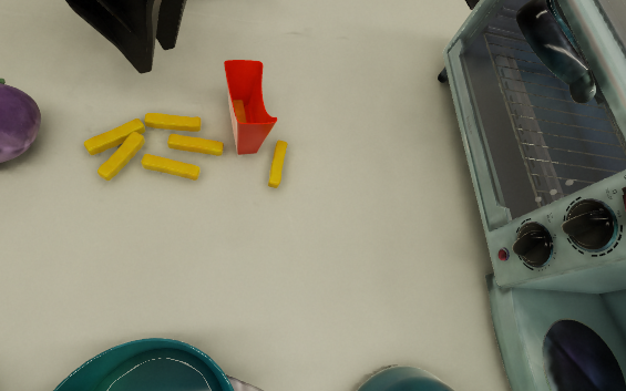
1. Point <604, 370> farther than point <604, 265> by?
7.7 cm.
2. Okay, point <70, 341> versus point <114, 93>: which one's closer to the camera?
The nearer one is point <70, 341>.
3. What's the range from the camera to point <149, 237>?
32.6 cm.
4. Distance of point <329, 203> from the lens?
Around 38.1 cm.
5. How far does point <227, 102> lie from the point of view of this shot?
Maybe 39.8 cm.
